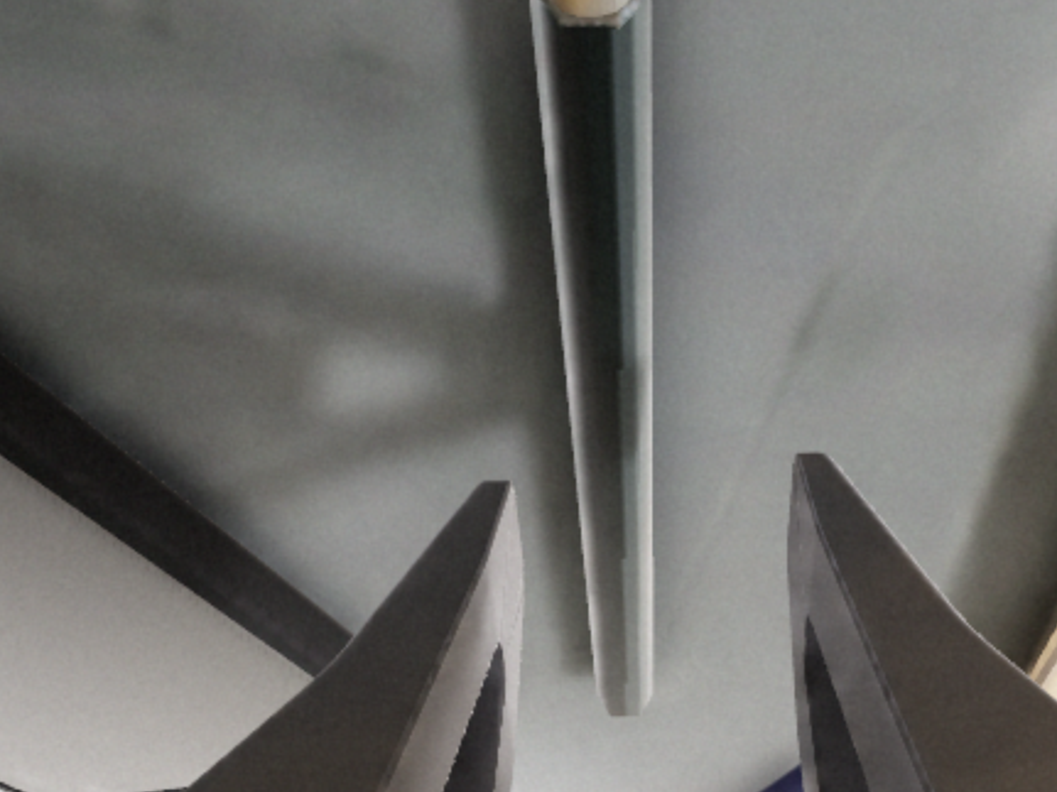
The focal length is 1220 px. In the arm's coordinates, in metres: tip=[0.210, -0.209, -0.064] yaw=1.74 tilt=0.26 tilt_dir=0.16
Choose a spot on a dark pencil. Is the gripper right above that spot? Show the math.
Dark pencil: at (604, 167)
Where the gripper would land: (654, 330)
Offset right in the picture ≈ -0.004 m
Offset up in the picture ≈ 0.031 m
Picture right, in the arm's axes = (cos(yaw), sin(yaw)) = (cos(1.74), sin(1.74)) = (-0.168, 0.986)
Picture up, in the arm's axes = (-sin(yaw), cos(yaw)) = (-0.986, -0.168)
Move = offset right * picture right + offset up * picture up = -0.004 * (-0.168, 0.986) + 0.031 * (-0.986, -0.168) = (-0.030, -0.009) m
Target = tip + move = (0.210, -0.209) + (-0.030, -0.009) = (0.180, -0.218) m
Length of the move = sqrt((-0.030)^2 + (-0.009)^2) = 0.031 m
Lined up (within 0.02 m)? 0.031 >= 0.02, so no
